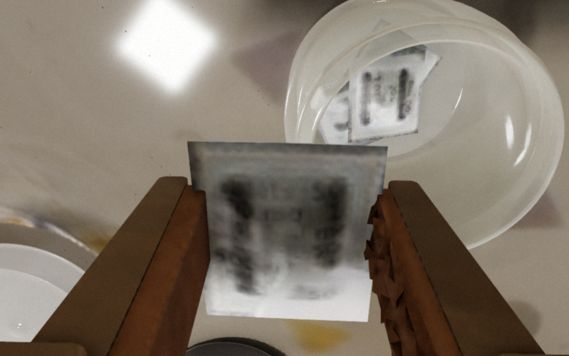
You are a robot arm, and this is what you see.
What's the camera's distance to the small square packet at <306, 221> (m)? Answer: 0.063 m
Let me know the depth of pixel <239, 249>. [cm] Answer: 6.6 cm
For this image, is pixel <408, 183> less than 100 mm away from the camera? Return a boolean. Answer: true
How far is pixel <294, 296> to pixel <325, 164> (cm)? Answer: 2.3 cm
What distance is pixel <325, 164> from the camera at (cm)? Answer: 6.1 cm
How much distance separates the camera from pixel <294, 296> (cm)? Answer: 7.1 cm
